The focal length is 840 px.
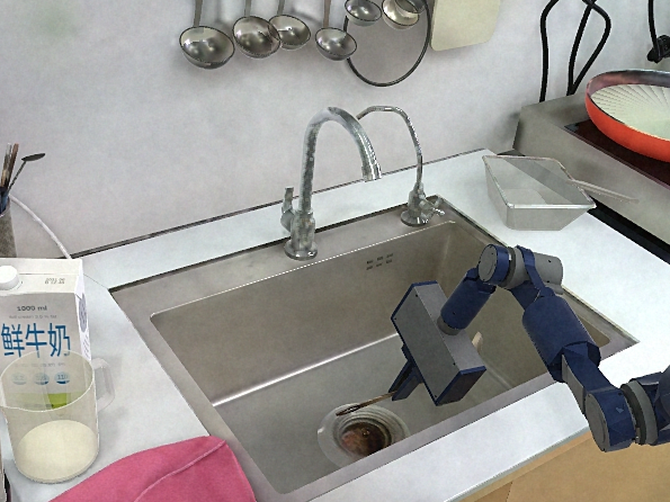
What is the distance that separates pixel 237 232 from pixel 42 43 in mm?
418

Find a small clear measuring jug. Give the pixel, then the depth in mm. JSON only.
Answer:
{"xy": [61, 457], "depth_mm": 875}

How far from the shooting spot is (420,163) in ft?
4.424

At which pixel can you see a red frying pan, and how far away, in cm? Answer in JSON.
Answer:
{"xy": [659, 99], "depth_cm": 160.1}

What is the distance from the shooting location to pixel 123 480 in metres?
0.903

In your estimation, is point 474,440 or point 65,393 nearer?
point 65,393

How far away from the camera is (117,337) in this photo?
1097mm

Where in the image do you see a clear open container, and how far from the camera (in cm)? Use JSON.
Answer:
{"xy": [548, 196], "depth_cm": 148.0}

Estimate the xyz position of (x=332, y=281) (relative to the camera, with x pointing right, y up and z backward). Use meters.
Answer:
(-0.004, -0.049, -1.328)

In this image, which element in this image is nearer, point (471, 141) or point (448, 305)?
point (448, 305)

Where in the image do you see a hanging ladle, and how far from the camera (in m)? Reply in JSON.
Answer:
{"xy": [201, 39], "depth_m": 1.164}

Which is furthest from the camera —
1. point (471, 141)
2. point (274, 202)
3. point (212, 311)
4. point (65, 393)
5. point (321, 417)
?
point (471, 141)

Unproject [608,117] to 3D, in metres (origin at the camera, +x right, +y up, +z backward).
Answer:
(0.472, 0.230, -1.452)

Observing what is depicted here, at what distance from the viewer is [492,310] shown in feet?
4.575

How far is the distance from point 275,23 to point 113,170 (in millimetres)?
315

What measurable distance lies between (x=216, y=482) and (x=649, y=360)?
61.9 cm

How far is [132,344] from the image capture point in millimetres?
1087

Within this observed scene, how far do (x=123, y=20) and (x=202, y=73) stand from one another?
0.145m

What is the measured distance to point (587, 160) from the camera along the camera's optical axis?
1.496m

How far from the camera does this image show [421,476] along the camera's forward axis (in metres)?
0.950

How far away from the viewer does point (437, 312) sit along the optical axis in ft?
3.848

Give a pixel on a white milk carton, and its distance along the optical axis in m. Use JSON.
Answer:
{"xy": [61, 312], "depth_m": 0.882}

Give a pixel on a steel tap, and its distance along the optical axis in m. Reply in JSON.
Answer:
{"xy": [303, 220], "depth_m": 1.257}
